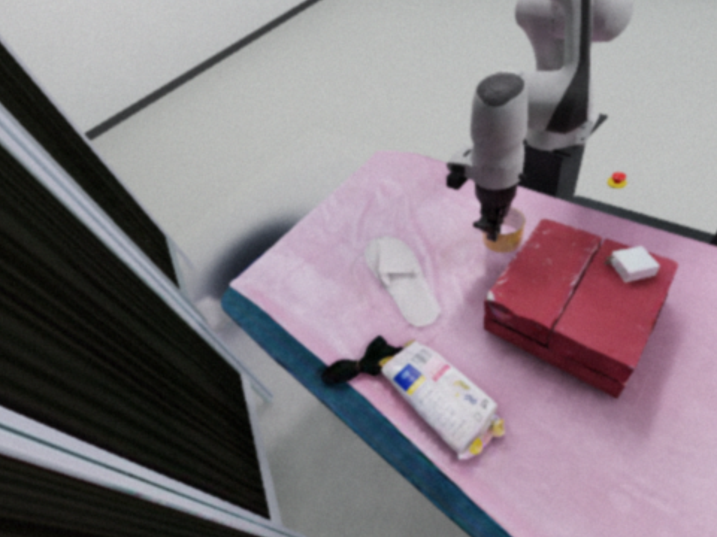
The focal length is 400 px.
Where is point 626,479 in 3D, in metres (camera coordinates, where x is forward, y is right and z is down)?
(0.618, 0.392, 0.306)

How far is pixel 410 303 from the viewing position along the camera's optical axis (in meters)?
0.87

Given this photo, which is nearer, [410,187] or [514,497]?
[514,497]

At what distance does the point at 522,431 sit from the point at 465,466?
0.360 ft

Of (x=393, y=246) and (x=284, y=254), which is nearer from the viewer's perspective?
(x=393, y=246)

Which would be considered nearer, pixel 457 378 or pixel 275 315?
pixel 457 378

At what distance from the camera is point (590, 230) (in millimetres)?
891

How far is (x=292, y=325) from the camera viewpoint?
0.91 m

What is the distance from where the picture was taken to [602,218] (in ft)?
2.96

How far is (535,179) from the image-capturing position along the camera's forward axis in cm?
117.1

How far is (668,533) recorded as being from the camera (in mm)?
575

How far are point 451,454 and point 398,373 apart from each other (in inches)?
6.03

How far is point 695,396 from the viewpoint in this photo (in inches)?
26.03

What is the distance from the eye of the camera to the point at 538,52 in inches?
36.18

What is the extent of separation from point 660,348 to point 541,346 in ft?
0.69

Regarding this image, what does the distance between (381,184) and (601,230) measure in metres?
0.56

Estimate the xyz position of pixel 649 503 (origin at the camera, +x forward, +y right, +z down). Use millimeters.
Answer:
(597, 407, 327)
